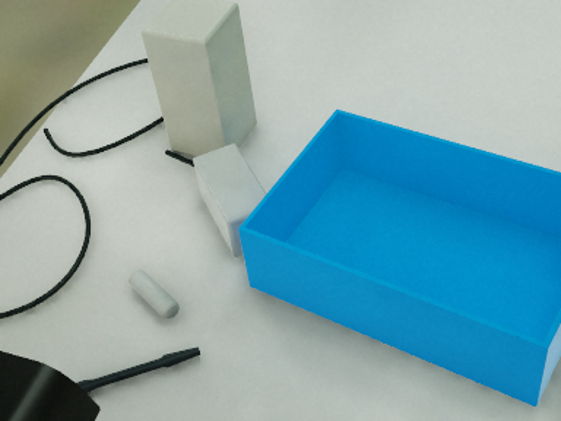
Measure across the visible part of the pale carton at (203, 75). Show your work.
Real size ≈ 8.6 cm
Edges: (153, 83), (248, 68)
Size in pixels = √((248 - 153)² + (83 - 68)²) = 96 px
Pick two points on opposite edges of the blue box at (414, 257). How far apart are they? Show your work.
Real size ≈ 16.5 cm
Edges: (379, 341), (463, 144)
Size in pixels = √((463 - 379)² + (341 - 144)²) = 214 px
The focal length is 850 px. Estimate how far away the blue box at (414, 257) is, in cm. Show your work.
Distance = focal length · real size / size in pixels = 850 · 16.5 / 214 = 65.5 cm
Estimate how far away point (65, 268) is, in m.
0.71
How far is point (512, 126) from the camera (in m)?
0.75
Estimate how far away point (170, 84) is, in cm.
73.0
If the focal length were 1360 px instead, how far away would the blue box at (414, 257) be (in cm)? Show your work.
Distance = focal length · real size / size in pixels = 1360 · 16.5 / 214 = 104.9 cm
